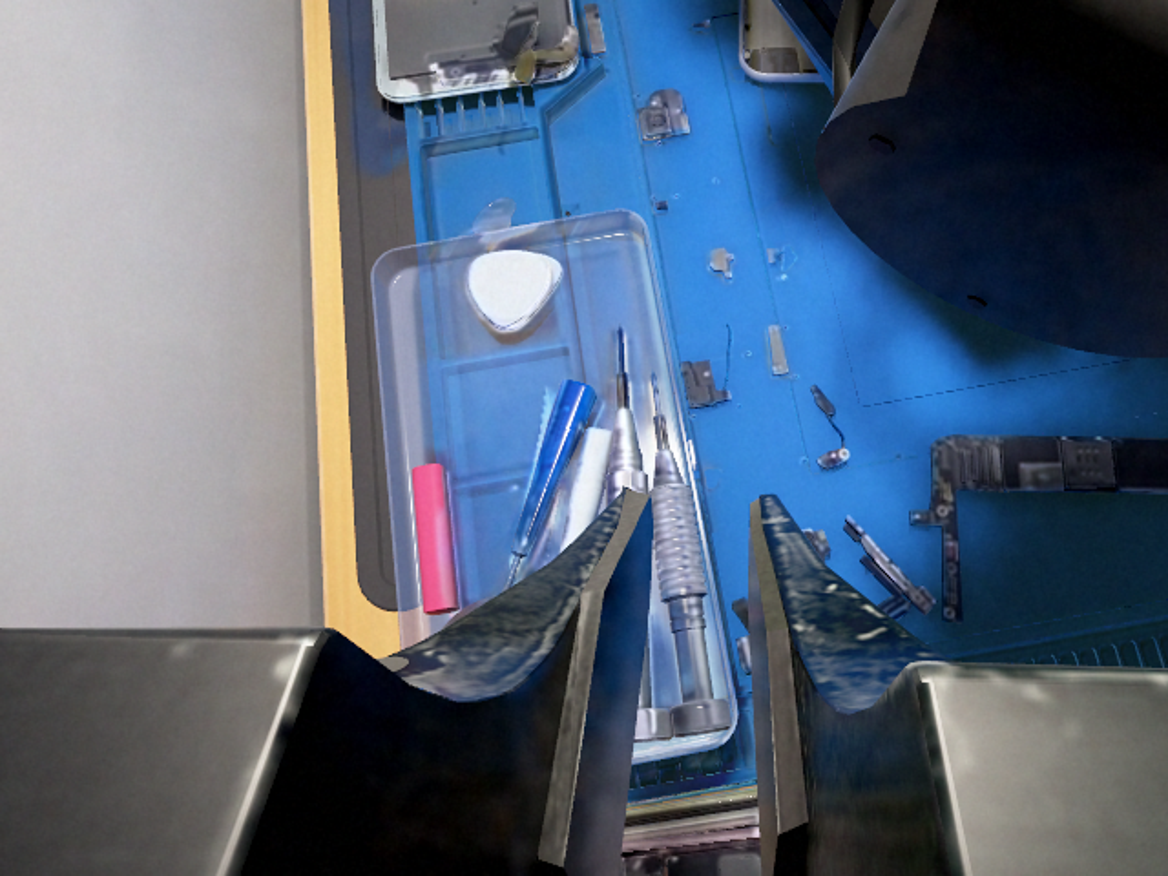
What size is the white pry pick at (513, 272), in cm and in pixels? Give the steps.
Physical size ≈ 2.7 cm
Endpoints: (479, 308), (533, 253)
Size in the image = sqrt((533 - 479)^2 + (308 - 253)^2) = 77 px
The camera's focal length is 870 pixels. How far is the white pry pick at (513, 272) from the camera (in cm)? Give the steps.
Distance from the camera = focal length * physical size / size in the image = 870 * 2.7 / 77 = 30.5 cm
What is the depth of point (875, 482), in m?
0.287
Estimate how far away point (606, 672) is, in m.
0.101
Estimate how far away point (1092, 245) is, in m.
0.102
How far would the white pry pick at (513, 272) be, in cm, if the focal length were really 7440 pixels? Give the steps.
Distance from the camera = focal length * physical size / size in the image = 7440 * 2.7 / 77 = 260.9 cm
